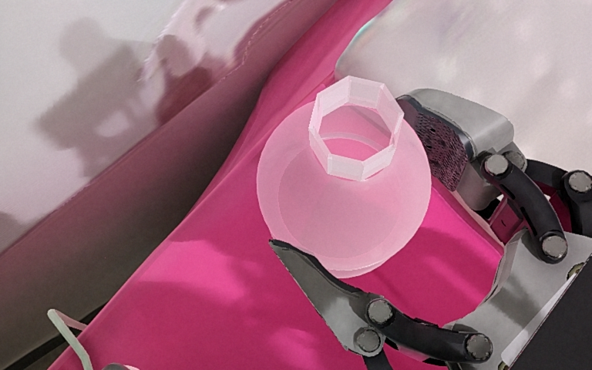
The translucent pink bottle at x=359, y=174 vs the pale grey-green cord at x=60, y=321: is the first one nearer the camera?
yes
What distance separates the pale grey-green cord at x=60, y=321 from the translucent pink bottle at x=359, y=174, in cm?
About 30.7 cm.
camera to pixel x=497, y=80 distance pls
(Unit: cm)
41.4 cm from the camera.
